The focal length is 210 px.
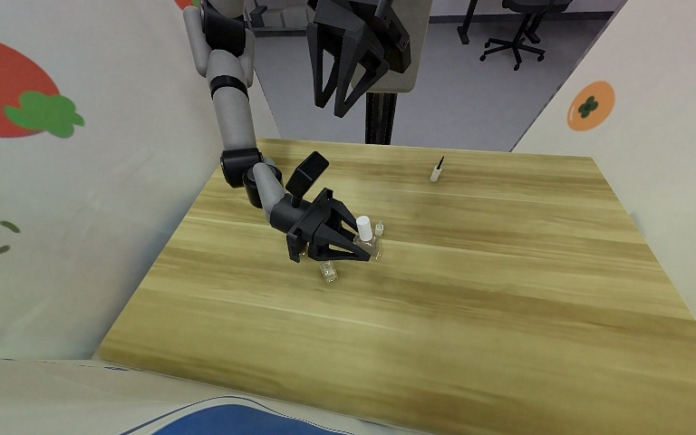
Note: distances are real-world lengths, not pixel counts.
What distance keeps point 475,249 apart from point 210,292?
54.1cm

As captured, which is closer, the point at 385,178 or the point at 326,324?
the point at 326,324

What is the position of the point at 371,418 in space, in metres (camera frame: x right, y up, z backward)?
(0.034, -0.293, -0.306)

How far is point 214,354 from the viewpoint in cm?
35.9

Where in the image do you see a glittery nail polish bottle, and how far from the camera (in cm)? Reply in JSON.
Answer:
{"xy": [377, 241], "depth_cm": 26.7}

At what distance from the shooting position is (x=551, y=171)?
53.1 cm

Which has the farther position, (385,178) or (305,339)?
(385,178)

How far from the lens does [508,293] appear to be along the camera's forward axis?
15.19 inches

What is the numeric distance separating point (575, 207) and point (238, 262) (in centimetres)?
75.2

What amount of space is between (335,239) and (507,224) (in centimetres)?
41.4

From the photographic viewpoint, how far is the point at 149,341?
37.5 cm

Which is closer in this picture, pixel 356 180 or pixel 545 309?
pixel 545 309

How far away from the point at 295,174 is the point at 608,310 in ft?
1.848

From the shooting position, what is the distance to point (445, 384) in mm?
322

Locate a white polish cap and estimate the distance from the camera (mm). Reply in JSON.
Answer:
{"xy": [361, 223], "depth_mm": 250}

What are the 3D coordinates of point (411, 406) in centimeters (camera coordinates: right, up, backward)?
(9.5, -28.0, -31.1)

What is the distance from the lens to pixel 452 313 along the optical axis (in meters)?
0.373

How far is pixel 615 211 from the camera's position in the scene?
46.2 cm

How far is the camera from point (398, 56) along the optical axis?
0.916ft
